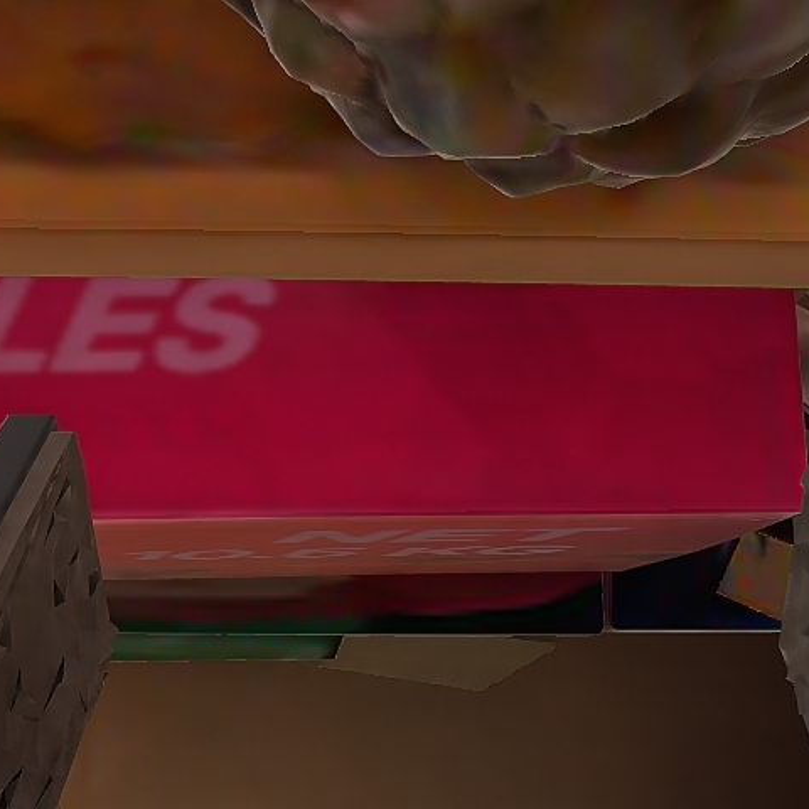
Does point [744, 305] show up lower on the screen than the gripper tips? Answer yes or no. no
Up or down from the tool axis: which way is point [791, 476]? down
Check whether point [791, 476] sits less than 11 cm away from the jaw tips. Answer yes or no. no
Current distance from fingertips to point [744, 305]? approx. 21 cm
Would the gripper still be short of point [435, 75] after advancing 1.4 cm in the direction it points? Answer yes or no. yes
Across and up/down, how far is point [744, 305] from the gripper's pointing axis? right 7 cm, then down 7 cm
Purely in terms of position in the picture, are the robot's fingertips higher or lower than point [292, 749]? higher
